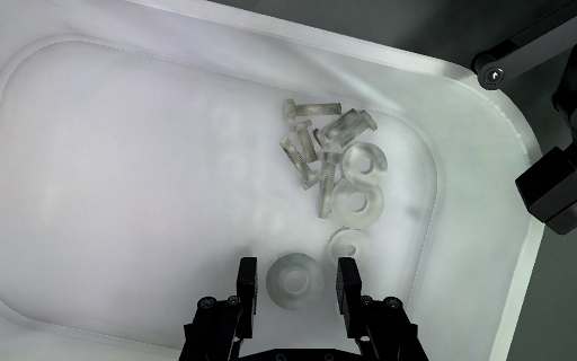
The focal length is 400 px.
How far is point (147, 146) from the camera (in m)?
0.190
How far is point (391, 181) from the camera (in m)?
0.195
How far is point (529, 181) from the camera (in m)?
0.126
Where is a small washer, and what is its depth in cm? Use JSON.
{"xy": [354, 239], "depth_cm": 19.3}
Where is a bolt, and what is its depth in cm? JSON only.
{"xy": [327, 111], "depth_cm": 18.4}
